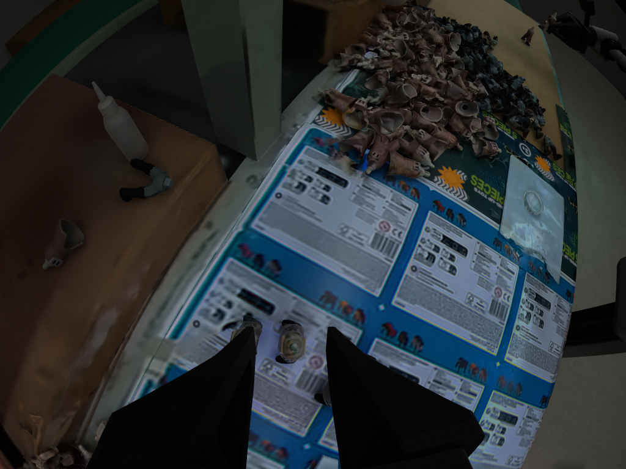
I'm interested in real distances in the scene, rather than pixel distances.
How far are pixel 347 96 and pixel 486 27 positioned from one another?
22.78 inches

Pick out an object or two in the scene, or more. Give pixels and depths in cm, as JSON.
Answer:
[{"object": "toy torso", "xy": [457, 121], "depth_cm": 29.7}, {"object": "printed sheet", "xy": [570, 142], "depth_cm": 36.3}, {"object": "pale flat sheet", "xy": [538, 230], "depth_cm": 28.2}]

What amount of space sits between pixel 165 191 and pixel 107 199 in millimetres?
57

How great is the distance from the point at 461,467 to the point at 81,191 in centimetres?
29.1

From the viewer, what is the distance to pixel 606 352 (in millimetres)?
388

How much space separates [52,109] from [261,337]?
37.5 cm

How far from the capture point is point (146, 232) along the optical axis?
0.186 metres

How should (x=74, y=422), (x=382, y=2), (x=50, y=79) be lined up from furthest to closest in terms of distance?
(x=382, y=2), (x=50, y=79), (x=74, y=422)

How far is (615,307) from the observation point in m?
0.304

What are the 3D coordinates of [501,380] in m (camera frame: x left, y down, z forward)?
(-0.194, 0.150, 0.220)

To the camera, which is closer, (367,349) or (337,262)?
(367,349)

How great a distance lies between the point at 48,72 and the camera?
1.076 feet

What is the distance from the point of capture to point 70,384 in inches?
5.71

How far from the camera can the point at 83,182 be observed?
0.638 ft

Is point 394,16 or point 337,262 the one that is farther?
point 394,16

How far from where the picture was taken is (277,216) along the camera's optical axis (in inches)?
10.22

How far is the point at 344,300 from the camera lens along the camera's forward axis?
0.782 feet

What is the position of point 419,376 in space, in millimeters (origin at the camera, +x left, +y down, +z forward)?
(-94, 127, 219)
